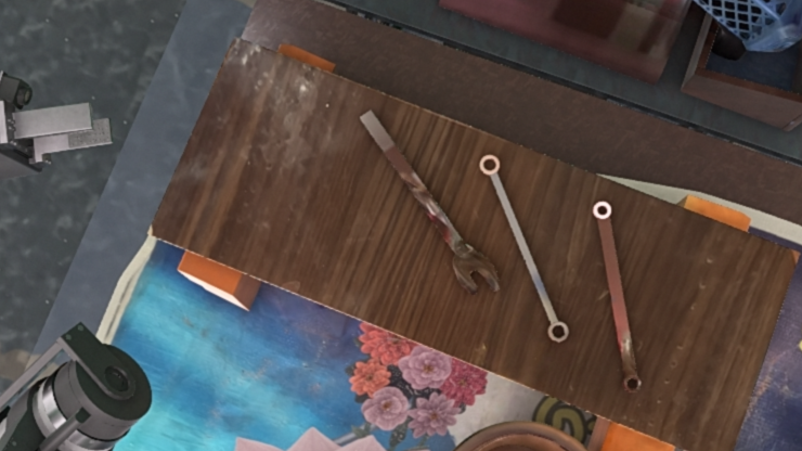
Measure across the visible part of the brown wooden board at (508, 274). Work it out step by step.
Actual span ≈ 58.8 cm
Edges: (183, 153), (760, 368)
Span in pixels = √((760 − 183)² + (368 − 153)²) = 616 px
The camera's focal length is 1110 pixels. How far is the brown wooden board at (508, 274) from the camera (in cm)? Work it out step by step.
Depth = focal length × actual span ÷ span in pixels = 1110 × 58.8 ÷ 616 = 106.0 cm
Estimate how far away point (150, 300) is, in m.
1.195
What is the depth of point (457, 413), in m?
1.171
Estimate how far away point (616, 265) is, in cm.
105.0
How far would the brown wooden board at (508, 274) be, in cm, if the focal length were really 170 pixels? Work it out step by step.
Depth = focal length × actual span ÷ span in pixels = 170 × 58.8 ÷ 616 = 16.2 cm
